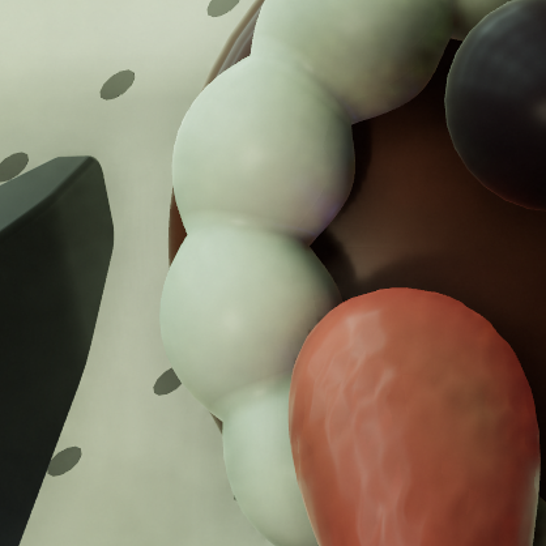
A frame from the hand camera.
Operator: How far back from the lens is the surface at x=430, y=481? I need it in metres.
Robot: 0.064
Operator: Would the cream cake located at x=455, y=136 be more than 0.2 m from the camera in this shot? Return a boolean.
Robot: false
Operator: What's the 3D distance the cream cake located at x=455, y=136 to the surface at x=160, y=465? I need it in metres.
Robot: 0.084
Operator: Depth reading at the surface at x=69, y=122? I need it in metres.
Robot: 0.138
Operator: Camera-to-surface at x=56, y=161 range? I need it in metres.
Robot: 0.110
